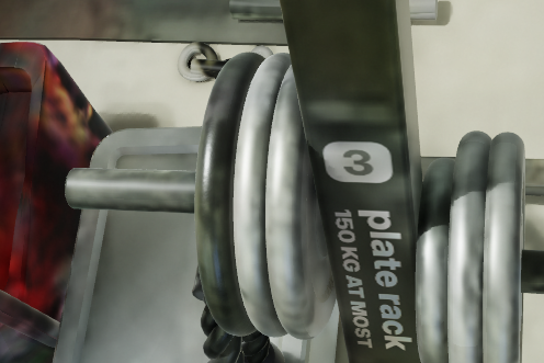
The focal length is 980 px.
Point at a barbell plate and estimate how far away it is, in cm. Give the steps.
Pixel: (256, 301)
Opposite edges: (259, 330), (263, 61)
Span in pixels = sqrt((263 - 259)**2 + (330 - 61)**2) = 269 px
Real span ~ 14.5 cm
Depth = focal length * real span / span in pixels = 980 * 14.5 / 269 = 52.8 cm
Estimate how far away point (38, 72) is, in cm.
126.8
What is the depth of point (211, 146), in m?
0.498
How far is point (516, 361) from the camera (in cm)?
51.0
